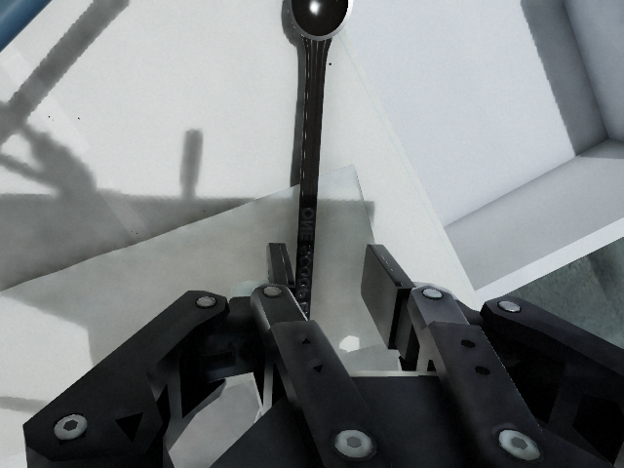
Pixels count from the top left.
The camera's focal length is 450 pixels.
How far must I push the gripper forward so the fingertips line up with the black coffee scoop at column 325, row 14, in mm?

approximately 14 mm

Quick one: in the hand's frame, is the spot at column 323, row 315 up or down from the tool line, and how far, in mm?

30 mm down

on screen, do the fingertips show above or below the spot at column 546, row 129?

below

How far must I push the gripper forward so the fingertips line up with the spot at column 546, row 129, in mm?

approximately 183 mm

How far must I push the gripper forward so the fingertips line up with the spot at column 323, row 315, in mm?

approximately 15 mm

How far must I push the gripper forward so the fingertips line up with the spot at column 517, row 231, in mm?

approximately 130 mm

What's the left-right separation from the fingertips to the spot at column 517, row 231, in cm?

15.5 cm to the right

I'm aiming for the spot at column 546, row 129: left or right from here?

right

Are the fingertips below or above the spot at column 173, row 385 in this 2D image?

above

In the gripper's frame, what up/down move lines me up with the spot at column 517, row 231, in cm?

3.4 cm down

